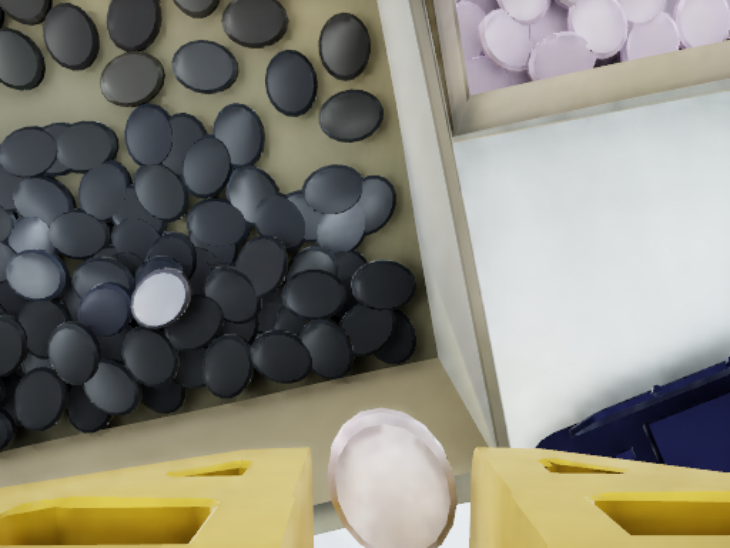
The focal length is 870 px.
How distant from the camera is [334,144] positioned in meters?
0.17

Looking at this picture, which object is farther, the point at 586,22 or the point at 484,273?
the point at 484,273

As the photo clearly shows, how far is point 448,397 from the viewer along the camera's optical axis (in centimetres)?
14.5

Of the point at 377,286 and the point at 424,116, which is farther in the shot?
the point at 377,286

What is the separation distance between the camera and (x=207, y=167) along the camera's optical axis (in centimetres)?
16.9

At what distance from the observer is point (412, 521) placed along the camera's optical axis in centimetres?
7.0

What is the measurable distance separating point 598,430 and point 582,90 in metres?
0.10

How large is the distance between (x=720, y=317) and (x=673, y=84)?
9.1 cm

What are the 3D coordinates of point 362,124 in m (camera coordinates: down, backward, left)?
(-0.029, -0.168, 0.000)

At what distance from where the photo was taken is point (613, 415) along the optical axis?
17.3 cm

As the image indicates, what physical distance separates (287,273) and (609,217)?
66 millimetres

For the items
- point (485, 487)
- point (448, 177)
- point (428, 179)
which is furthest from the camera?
point (428, 179)

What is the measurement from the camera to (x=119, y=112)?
0.17 metres

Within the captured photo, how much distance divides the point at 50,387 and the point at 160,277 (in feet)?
0.11

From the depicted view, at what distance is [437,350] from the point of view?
176 millimetres

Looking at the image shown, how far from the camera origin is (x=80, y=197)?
0.17 metres

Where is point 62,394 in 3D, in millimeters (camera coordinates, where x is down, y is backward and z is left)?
(24, -171, 60)
